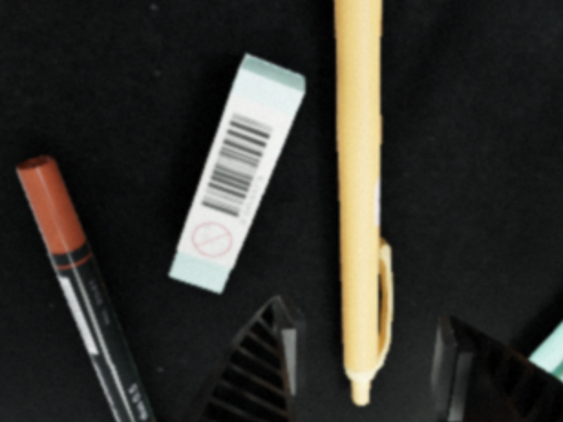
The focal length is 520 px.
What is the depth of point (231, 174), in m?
0.123
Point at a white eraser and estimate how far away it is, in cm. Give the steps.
Pixel: (211, 263)
Endpoints: (195, 284), (277, 65)
Span in pixels = √((277 - 195)² + (284 - 65)²) = 234 px
Physical span ≈ 6.0 cm
Depth = focal length · physical span / span in pixels = 520 · 6.0 / 234 = 13.3 cm
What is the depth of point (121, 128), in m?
0.135
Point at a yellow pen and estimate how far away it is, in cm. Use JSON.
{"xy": [361, 26], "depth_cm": 11.1}
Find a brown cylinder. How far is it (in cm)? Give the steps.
Pixel: (59, 211)
Endpoints: (33, 159), (69, 251)
Span in pixels = √((69 - 33)² + (251 - 159)²) = 99 px
Physical span ≈ 2.6 cm
Depth = focal length · physical span / span in pixels = 520 · 2.6 / 99 = 13.7 cm
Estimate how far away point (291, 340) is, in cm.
8.8
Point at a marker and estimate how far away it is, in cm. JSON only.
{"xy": [110, 360], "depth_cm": 15.6}
